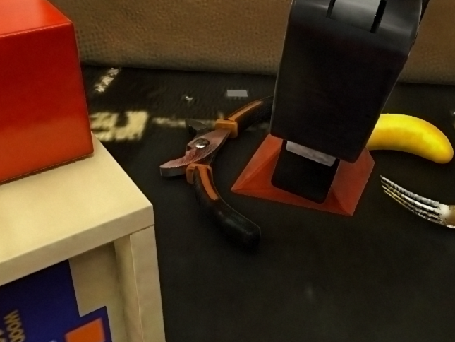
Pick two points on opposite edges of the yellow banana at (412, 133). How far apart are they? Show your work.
Actual size ≈ 2.8 cm
Edge pixels: (409, 152), (415, 117)
Size in pixels = sqrt((415 - 409)^2 + (152 - 117)^2) = 36 px
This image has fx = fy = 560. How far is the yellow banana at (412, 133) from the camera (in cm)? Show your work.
Distance from the camera = focal length * actual size / size in pixels = 560 * 2.8 / 36 = 43.6 cm
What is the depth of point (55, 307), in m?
0.179
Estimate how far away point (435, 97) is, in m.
0.534
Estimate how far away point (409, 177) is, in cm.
42.0
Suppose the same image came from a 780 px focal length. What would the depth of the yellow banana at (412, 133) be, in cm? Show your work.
Distance from the camera = focal length * actual size / size in pixels = 780 * 2.8 / 36 = 60.7 cm
